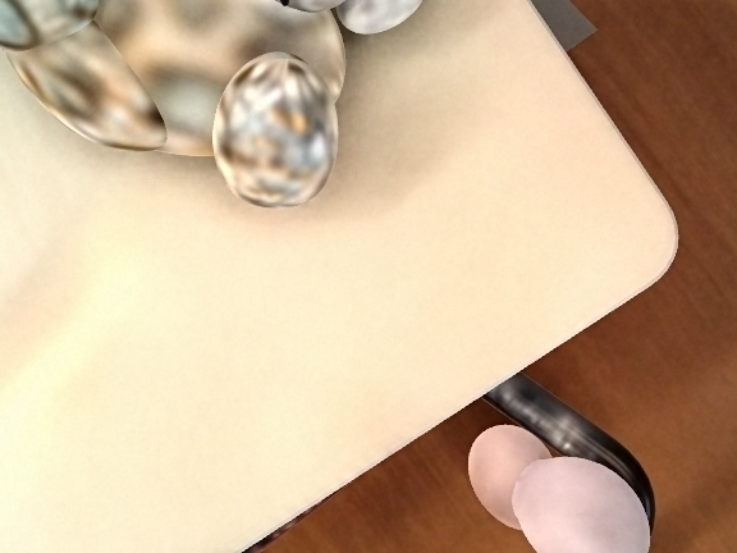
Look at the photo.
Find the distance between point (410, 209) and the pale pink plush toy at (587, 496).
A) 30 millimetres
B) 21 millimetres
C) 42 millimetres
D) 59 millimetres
D
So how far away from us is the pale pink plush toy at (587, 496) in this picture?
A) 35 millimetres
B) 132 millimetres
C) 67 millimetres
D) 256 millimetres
B
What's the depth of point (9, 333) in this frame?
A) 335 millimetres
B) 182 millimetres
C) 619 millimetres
B
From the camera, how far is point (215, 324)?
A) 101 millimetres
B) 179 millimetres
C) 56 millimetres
B
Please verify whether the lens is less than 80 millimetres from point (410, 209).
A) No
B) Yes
A
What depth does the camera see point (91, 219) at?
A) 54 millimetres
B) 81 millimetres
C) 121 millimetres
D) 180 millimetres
D
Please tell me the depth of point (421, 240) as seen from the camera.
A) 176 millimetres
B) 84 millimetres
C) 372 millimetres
A
